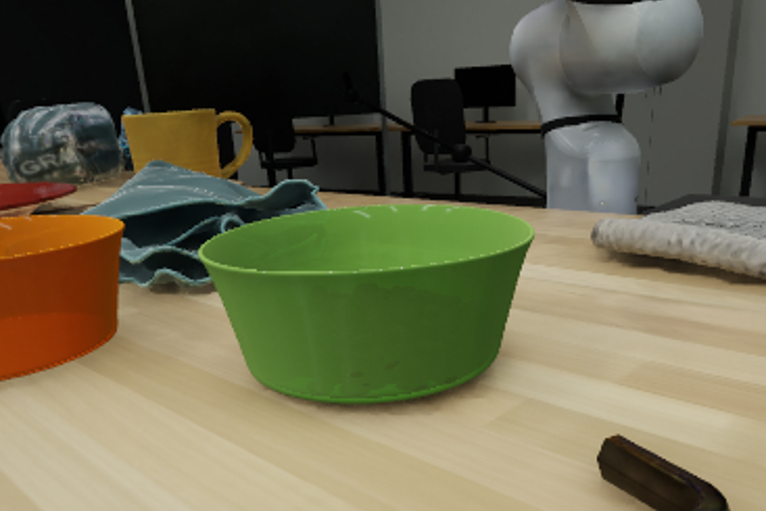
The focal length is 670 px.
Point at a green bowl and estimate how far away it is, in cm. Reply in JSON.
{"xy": [460, 268], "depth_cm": 19.6}
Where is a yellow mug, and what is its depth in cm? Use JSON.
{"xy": [168, 138], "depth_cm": 64.8}
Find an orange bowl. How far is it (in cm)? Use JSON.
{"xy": [46, 318], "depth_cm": 25.5}
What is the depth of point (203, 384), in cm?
24.8
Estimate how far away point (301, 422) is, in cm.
21.4
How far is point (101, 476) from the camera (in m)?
0.188
